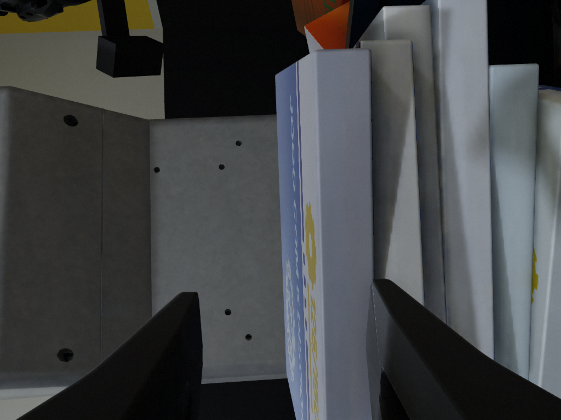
Question: Distance of the white flat box at pixel 468,280 from the lens? Report lengths in centimeters. Round it. Don't use digits.
Answer: seventeen centimetres

Question: Is the point at 31,101 nearer than 20 centimetres to the camera or not? Return a boolean.
Answer: false

Question: Distance from the white flat box at pixel 468,280 to the point at 338,207? Report lengths in centimeters. Round it. Don't use digits.
Answer: four centimetres

Question: camera to the point at 384,367 distance pls
Report lengths in centimeters. Round it. Don't use digits.
Answer: nine centimetres

Question: From where the camera sits, does the point at 338,207 lie nearer than the point at 548,45? Return a boolean.
Answer: true

Question: between the point at 152,141 and the point at 344,399 which is further from camera
Answer: the point at 152,141

